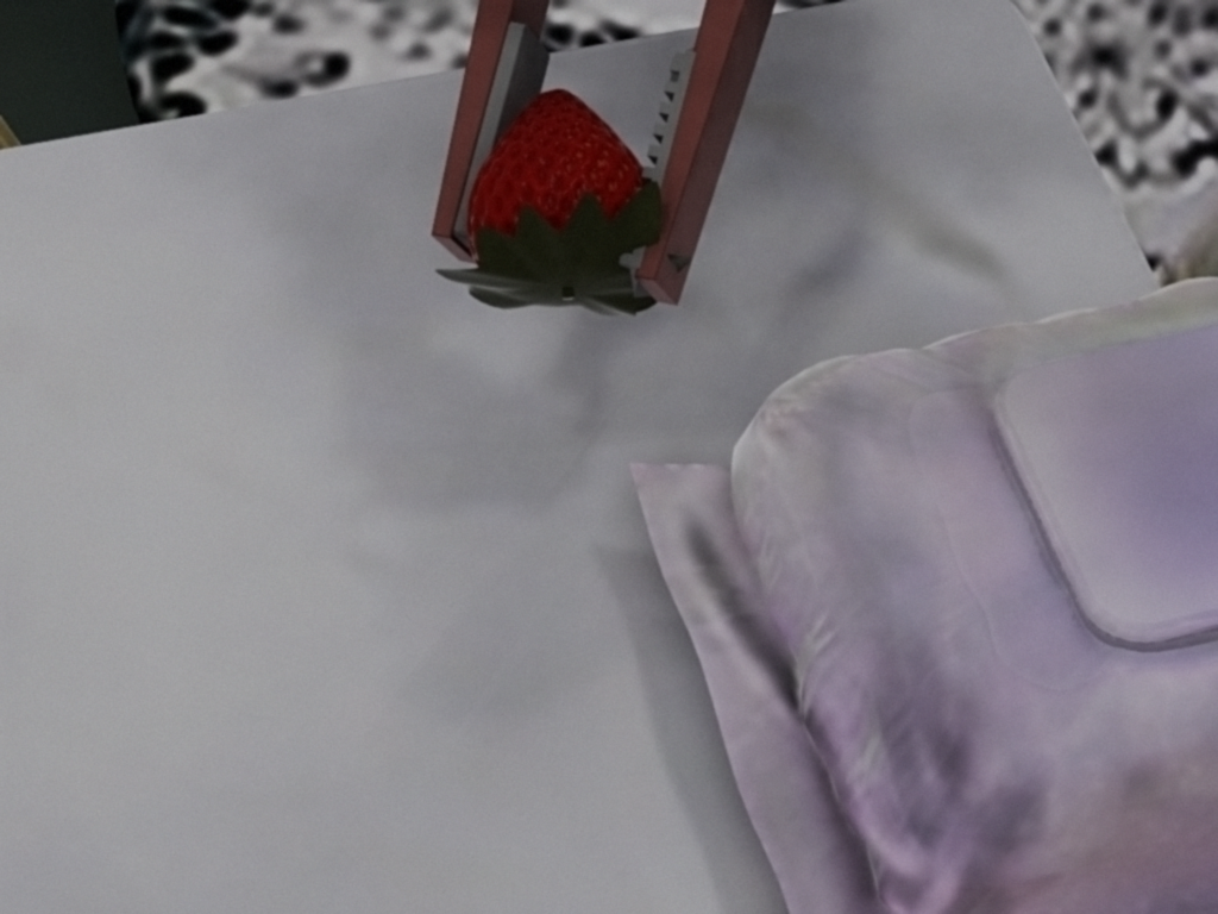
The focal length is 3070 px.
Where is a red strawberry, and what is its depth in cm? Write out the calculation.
Pixel: (584, 206)
Edge pixels: (537, 305), (613, 130)
Span in the image = √((613 − 537)² + (305 − 130)²) = 191 px
Physical span ≈ 3.4 cm
Depth = focal length × physical span ÷ span in the image = 3070 × 3.4 ÷ 191 = 54.6 cm
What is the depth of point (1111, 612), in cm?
49.4
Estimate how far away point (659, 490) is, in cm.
56.4
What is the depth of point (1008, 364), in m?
0.54
